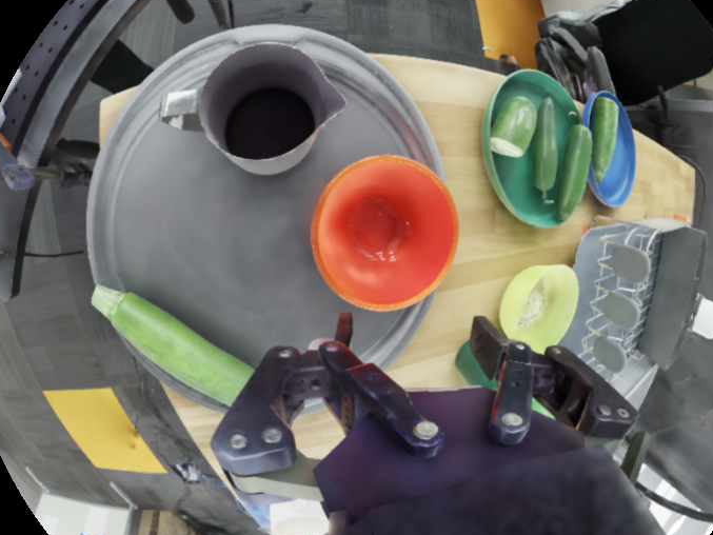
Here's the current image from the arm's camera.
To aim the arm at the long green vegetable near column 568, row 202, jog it 8.1 in right and 3.1 in up.
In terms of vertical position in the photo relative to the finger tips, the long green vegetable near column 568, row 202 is further up.
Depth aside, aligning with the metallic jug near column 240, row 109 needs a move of 4.9 in left and 5.9 in up.
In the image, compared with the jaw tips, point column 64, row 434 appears lower.
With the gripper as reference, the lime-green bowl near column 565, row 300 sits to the right.
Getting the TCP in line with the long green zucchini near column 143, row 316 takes 8.0 in left and 0.1 in down.
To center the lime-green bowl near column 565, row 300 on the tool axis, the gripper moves 9.1 in right and 1.9 in down.
